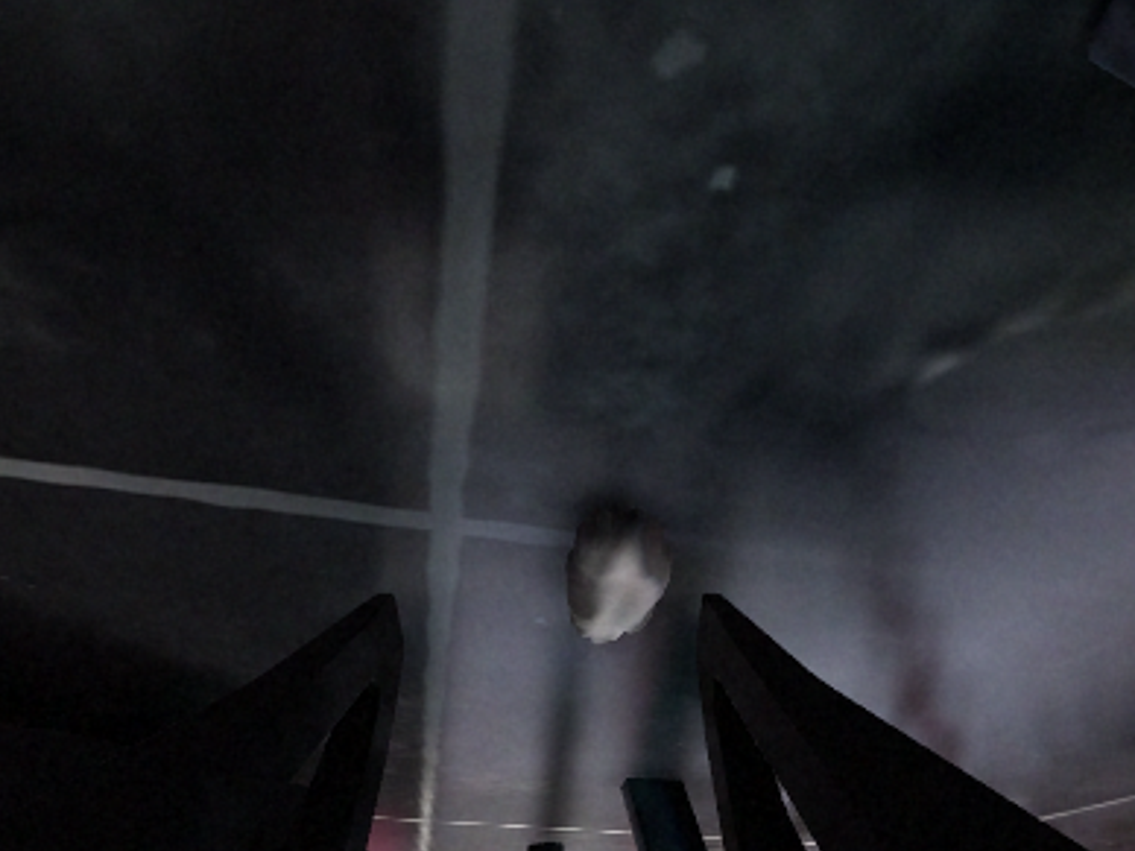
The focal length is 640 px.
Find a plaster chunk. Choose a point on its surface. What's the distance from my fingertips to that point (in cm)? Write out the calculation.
Where the fingertips would meet: pixel (548, 622), depth ≈ 11.4 cm
Plaster chunk: pixel (615, 592), depth ≈ 15.9 cm
Forward = object depth − fingertip depth = 15.9 − 11.4 = 4.5 cm
Right of the fingertips ≈ 1.5 cm
Down from the fingertips ≈ 0.1 cm
Straight-line distance = √(forward² + right² + down²) = √(4.5² + 1.5² + 0.1²) = 4.7 cm
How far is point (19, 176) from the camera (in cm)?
8.8
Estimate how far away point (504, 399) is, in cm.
12.0
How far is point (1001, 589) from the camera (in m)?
0.174
